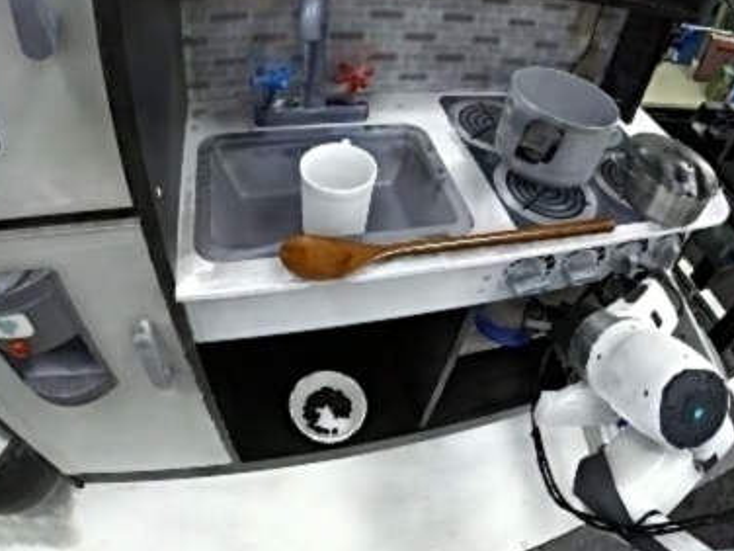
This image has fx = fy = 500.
In camera coordinates, the brown spoon at (325, 253) has a depth of 409 millimeters.
From where the picture was taken, the white cup at (340, 200) is about 434 millimeters away.
Looking through the camera, the grey pot at (531, 141) is about 416 millimeters away.
When the toy fridge door at (131, 389) and point (276, 362) are compared by distance to the camera, the closer is the toy fridge door at (131, 389).
Along the camera's viewing axis, the steel pot at (647, 202) is 469 millimeters out.
